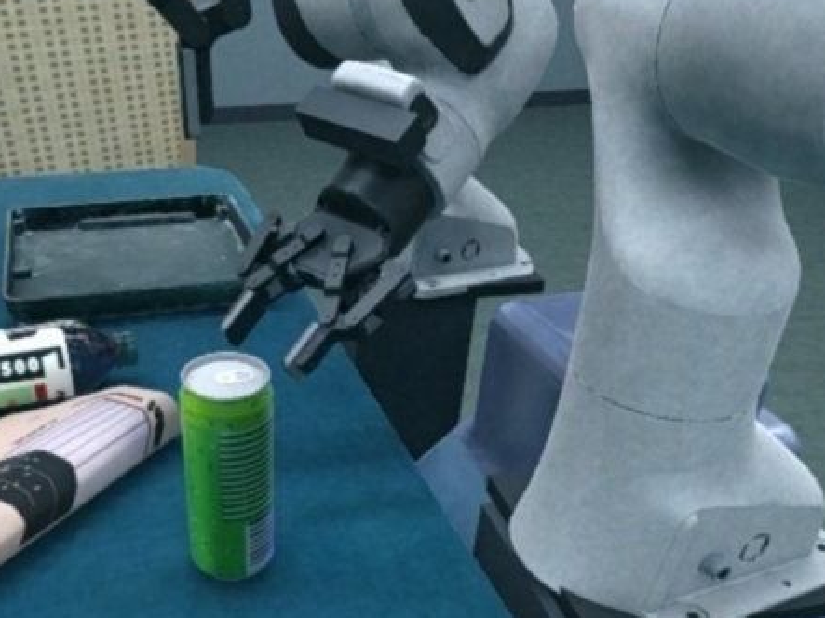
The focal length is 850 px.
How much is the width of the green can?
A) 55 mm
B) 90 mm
A
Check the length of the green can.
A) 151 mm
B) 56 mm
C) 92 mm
A
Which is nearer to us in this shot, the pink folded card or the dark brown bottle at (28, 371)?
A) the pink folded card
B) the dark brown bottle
A
